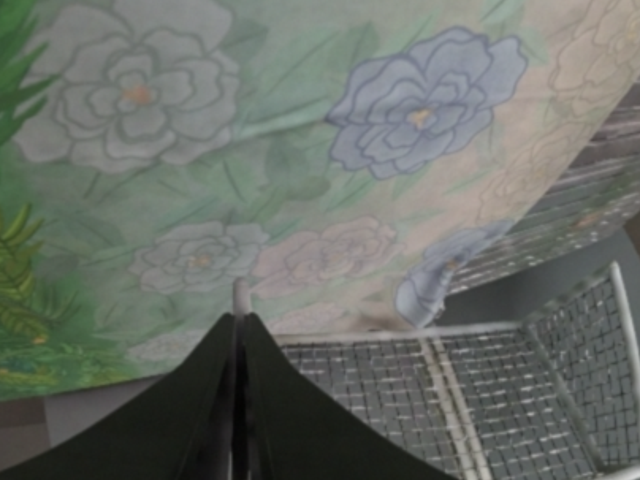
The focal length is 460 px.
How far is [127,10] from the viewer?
127 millimetres

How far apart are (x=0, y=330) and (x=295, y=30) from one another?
301mm

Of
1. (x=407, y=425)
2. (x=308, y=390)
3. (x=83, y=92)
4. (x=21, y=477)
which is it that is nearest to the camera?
(x=21, y=477)

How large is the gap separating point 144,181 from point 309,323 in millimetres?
342

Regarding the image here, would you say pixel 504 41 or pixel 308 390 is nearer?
pixel 308 390

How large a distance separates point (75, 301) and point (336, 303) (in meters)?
0.269

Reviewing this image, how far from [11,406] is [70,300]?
64.3 centimetres

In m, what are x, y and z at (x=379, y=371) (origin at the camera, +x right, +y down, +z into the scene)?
(0.082, 0.175, 0.604)

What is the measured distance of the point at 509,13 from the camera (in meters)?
0.188

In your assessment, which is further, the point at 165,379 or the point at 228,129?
the point at 228,129

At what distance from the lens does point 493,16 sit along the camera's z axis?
0.187 metres

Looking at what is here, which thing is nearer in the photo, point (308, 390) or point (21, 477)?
point (21, 477)

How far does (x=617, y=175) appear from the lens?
18.77 inches

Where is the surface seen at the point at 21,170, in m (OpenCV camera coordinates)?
(-0.125, -0.029, 0.165)

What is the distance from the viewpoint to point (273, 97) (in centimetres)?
18.8

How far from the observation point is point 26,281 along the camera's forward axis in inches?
9.43

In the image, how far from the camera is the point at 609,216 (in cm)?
63.0

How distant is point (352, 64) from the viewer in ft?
0.610

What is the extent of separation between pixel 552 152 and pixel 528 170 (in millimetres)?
25

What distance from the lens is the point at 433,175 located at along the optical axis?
0.302m

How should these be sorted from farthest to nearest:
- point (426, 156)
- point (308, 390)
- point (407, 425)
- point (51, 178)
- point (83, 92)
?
point (407, 425) → point (426, 156) → point (51, 178) → point (83, 92) → point (308, 390)

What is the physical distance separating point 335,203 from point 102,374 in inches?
13.50

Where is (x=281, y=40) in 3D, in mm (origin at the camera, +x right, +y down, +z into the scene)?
(-13, -75, 163)
